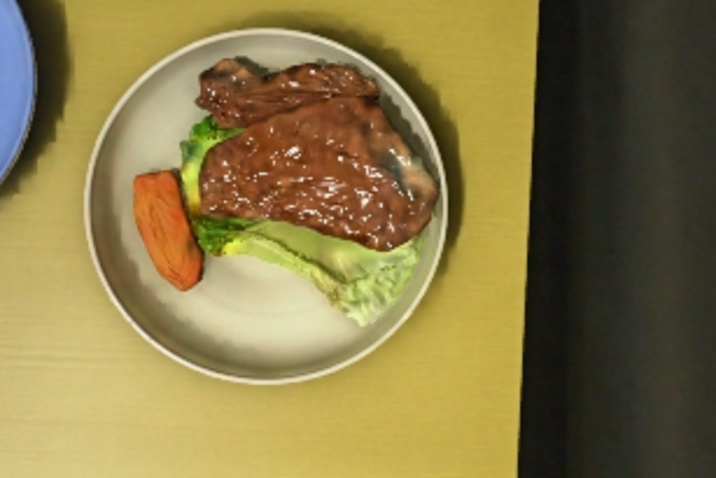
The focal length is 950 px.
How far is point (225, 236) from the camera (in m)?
0.57
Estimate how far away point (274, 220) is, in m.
0.56
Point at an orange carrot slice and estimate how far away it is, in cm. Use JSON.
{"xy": [169, 252], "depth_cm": 56.1}
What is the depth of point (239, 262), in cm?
57.7
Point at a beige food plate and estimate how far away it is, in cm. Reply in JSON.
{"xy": [264, 334], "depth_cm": 57.7}
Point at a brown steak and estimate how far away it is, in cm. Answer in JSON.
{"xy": [332, 155], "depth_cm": 55.5}
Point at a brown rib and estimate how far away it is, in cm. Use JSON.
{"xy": [255, 92], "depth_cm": 56.2}
